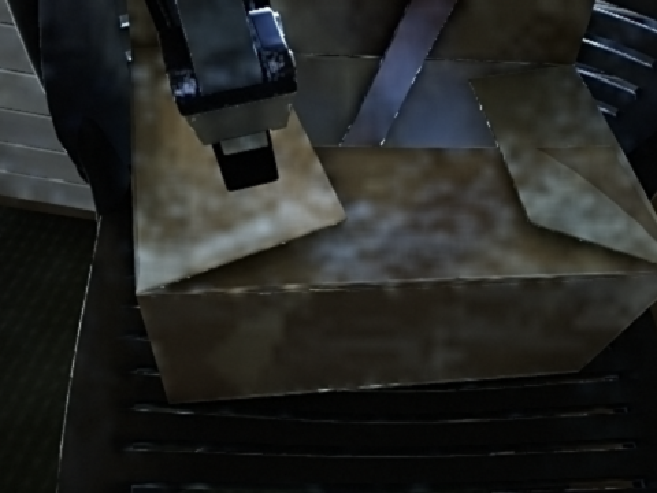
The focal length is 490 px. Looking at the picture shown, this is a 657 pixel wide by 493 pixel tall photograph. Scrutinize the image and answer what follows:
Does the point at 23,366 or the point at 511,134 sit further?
the point at 23,366

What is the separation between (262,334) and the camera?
0.270 m

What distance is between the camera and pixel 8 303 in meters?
0.866

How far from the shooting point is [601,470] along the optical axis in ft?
1.104

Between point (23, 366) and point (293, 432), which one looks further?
point (23, 366)

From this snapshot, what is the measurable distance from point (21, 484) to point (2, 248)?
1.433ft

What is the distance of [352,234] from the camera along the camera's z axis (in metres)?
0.266

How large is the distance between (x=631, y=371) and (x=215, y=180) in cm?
34.8

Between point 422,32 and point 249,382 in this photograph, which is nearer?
point 249,382

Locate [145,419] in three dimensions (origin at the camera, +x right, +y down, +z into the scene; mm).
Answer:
(-121, 115, 329)

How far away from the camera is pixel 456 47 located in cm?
37.6

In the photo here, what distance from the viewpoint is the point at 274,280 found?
0.784 ft

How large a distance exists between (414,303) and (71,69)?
11.10 inches

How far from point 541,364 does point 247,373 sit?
215 mm

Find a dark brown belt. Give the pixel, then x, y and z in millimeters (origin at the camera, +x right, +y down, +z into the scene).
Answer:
(381, 93), at (42, -121, 389)

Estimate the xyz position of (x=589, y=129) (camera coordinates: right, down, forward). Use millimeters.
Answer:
(189, -85, 351)

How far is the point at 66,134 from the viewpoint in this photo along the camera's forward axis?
37.3cm

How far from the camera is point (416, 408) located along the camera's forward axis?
0.376 metres
